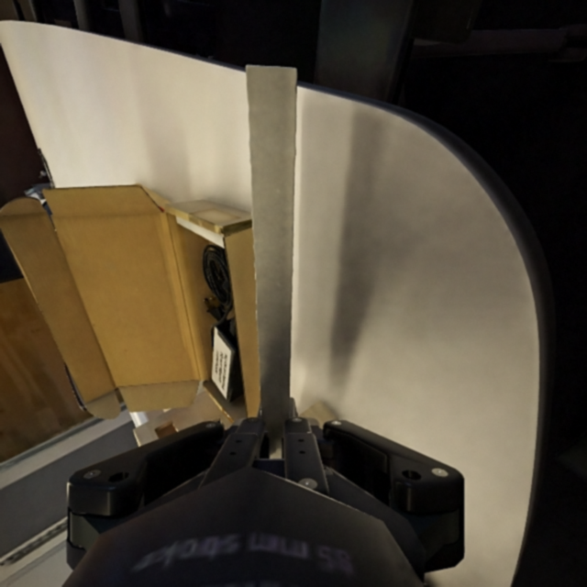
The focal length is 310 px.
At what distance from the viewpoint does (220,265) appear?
0.317m

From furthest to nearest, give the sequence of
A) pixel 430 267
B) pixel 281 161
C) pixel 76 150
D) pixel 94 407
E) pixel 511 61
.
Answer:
pixel 76 150, pixel 511 61, pixel 94 407, pixel 430 267, pixel 281 161

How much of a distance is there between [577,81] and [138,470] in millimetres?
930

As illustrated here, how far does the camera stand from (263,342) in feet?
0.399

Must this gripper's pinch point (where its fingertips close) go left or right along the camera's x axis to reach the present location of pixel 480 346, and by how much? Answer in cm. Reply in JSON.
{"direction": "right", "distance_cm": 10.7}

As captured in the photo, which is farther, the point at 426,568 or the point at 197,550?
the point at 426,568

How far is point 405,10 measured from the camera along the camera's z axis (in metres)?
0.260

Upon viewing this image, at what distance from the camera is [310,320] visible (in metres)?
0.271

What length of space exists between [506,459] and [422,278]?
111 mm

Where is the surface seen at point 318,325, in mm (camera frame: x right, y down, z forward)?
(22, 27, 264)

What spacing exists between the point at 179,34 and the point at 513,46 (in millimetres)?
737

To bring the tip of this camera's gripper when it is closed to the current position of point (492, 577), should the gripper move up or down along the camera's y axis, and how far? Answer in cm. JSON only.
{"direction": "down", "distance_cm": 11.7}

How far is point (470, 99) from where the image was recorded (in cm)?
75.2

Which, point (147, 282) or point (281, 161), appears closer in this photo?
point (281, 161)

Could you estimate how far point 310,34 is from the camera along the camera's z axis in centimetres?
49.0

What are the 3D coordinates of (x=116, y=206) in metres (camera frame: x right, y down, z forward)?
(-0.185, -0.090, 0.321)

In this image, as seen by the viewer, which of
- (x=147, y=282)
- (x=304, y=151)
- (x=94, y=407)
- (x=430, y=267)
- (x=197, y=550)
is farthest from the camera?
(x=94, y=407)

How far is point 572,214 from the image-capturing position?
67.9 cm

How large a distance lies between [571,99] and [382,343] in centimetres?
77.6

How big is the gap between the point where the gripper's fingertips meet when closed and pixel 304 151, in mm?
174

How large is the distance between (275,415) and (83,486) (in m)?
0.074

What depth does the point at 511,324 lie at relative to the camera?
0.485 ft

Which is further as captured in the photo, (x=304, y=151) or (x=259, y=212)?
(x=304, y=151)

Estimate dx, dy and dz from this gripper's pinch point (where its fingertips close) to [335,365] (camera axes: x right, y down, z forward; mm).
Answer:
(45, -12, 77)

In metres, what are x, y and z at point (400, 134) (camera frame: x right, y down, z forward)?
(0.055, -0.082, 0.159)

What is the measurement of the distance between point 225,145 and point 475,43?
0.648m

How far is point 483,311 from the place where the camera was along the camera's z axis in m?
0.156
